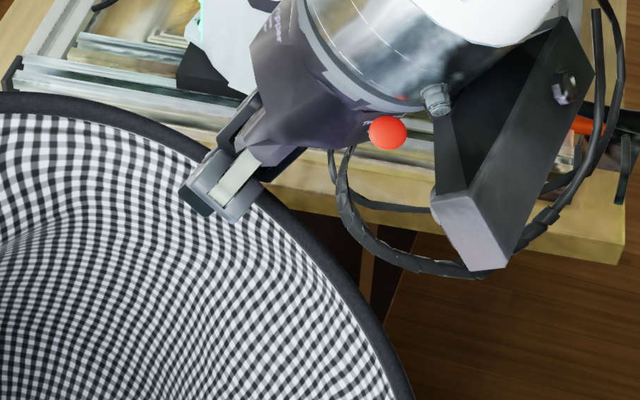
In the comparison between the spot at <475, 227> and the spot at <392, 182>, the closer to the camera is the spot at <475, 227>.
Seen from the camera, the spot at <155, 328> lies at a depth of 694 mm.
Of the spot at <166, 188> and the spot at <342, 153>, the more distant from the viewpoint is the spot at <342, 153>.
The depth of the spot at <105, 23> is 1072 mm.
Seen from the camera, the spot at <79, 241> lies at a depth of 649 mm.
